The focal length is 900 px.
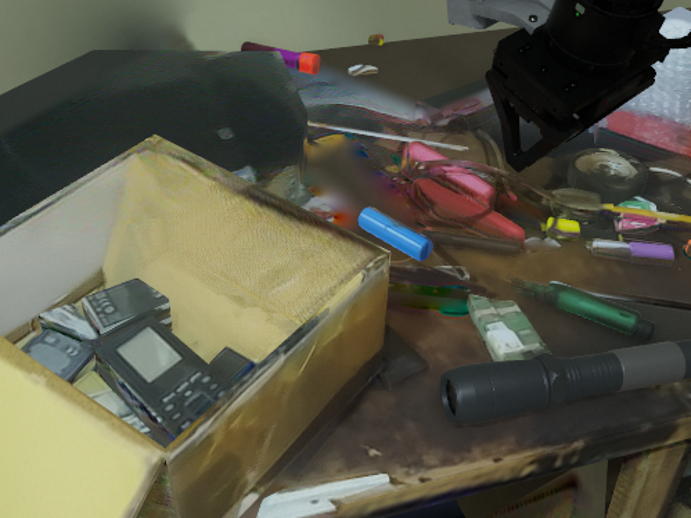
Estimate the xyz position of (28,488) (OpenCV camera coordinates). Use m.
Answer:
(-0.156, 0.113, 0.443)

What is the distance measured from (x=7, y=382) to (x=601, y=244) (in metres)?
0.466

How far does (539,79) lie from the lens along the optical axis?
53.2 centimetres

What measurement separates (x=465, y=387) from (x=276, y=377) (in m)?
0.137

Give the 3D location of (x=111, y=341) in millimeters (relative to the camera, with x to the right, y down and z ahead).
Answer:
(-149, 52, 572)

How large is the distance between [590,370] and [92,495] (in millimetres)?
324

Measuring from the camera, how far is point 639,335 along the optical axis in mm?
648

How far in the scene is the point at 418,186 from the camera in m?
0.769

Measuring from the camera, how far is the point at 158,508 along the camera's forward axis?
469mm

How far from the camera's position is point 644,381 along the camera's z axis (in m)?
0.596

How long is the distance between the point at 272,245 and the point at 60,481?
0.226 meters

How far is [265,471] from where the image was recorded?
20.73 inches

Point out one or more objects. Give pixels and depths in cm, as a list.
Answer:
- blue cylinder battery (409,238): 70.7 cm

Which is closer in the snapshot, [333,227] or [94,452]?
[94,452]

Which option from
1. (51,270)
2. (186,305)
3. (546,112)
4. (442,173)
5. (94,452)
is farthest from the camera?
(442,173)

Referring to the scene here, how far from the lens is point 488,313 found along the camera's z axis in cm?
65.2

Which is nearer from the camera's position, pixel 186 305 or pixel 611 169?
pixel 186 305

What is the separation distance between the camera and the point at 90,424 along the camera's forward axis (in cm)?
44.3
